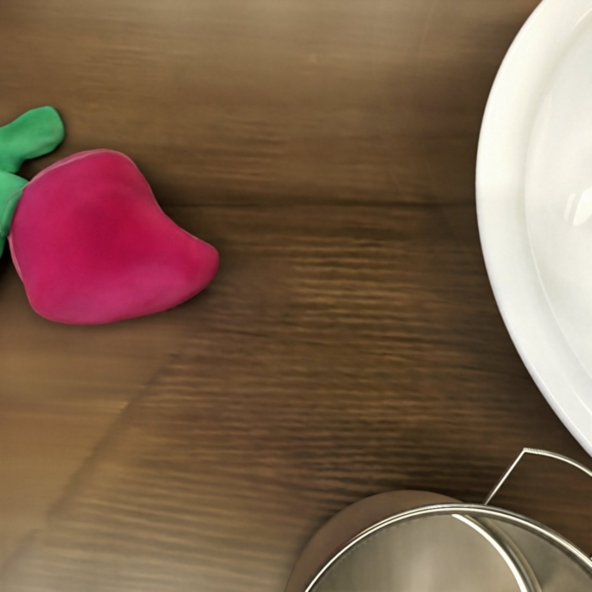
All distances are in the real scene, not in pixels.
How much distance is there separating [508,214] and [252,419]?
0.379 ft

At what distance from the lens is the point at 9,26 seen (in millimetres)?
262

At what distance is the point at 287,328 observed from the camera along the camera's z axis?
23.1 centimetres

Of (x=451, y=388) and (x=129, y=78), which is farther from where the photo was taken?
(x=129, y=78)

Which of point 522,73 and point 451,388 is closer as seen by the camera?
point 522,73

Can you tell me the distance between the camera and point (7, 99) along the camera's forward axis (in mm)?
254

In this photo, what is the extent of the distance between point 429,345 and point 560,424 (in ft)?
0.181

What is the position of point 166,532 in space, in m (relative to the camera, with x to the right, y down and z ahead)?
(-0.046, 0.084, 0.215)

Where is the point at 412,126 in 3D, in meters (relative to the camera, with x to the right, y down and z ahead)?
(0.048, -0.070, 0.251)

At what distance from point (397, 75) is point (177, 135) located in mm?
96

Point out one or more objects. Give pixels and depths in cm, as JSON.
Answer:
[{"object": "plush toy", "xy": [94, 231], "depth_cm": 19.7}]

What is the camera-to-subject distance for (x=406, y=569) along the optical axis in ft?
0.692

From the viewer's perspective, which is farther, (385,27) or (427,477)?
(385,27)

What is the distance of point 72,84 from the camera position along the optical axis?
25.5 cm

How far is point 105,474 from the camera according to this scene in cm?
21.9

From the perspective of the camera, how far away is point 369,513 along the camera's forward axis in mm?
181

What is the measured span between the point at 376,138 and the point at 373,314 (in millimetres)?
74

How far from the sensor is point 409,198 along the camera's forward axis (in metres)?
0.244
